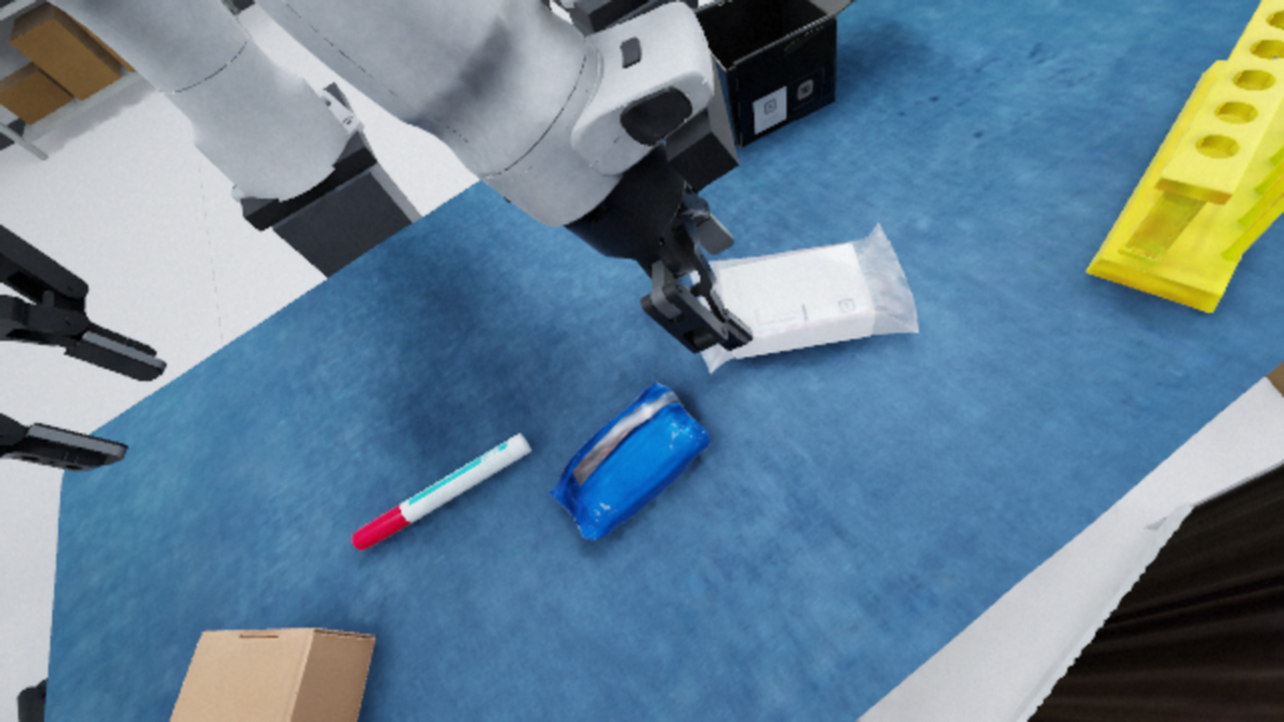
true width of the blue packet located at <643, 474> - 6.1 centimeters
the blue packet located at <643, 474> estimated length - 10.6 centimeters
